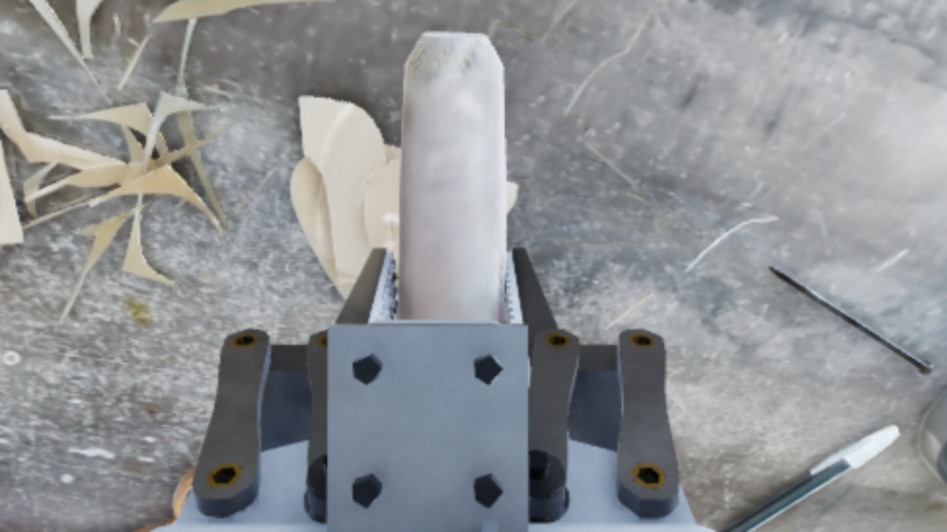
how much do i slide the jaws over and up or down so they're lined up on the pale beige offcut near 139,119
Left by 0.125 metres; up by 0.040 metres.
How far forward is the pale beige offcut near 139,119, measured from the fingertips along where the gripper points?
Roughly 0.062 metres.
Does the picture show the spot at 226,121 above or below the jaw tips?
Above.
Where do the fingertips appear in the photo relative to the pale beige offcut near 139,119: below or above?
Below.
